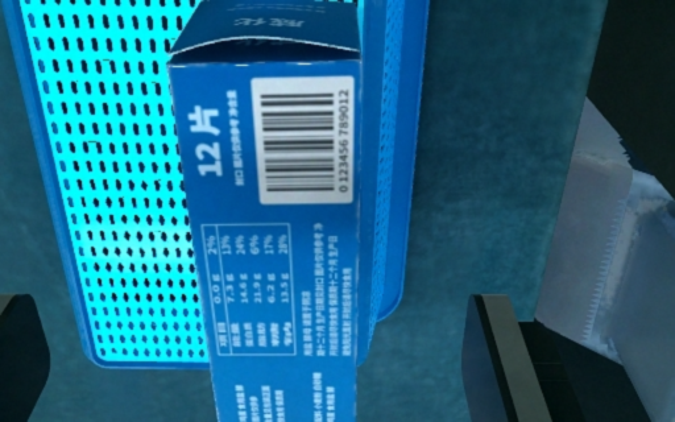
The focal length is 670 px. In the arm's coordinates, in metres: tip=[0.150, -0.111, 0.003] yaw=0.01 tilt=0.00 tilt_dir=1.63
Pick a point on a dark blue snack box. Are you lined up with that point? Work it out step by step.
Dark blue snack box: pixel (292, 194)
Where the gripper would land: (274, 194)
Offset right in the image ≈ 0.004 m
Offset up in the image ≈ 0.000 m
Image right, in the arm's axes = (cos(yaw), sin(yaw)) = (cos(0.01), sin(0.01)) = (1.000, 0.010)
Image up, in the arm's axes = (-sin(yaw), cos(yaw)) = (-0.010, 1.000)
Move = offset right × image right + offset up × image up = 0.004 × (1.000, 0.010) + 0.000 × (-0.010, 1.000) = (0.004, 0.000) m
Target = tip + move = (0.150, -0.111) + (0.004, 0.000) = (0.154, -0.111) m
Distance to move = √(0.004² + 0.000²) = 0.004 m
Lined up (within 0.02 m)? 0.004 < 0.02, so yes
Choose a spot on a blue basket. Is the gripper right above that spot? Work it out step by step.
Blue basket: pixel (104, 340)
Where the gripper would land: (274, 194)
Offset right in the image ≈ -0.142 m
Offset up in the image ≈ -0.224 m
Image right, in the arm's axes = (cos(yaw), sin(yaw)) = (cos(0.01), sin(0.01)) = (1.000, 0.010)
Image up, in the arm's axes = (-sin(yaw), cos(yaw)) = (-0.010, 1.000)
Move = offset right × image right + offset up × image up = -0.142 × (1.000, 0.010) + (-0.224) × (-0.010, 1.000) = (-0.140, -0.225) m
Target = tip + move = (0.150, -0.111) + (-0.140, -0.225) = (0.010, -0.336) m
Distance to move = √((-0.140)² + (-0.225)²) = 0.265 m
Lined up (within 0.02 m)? 0.265 ≥ 0.02, so no
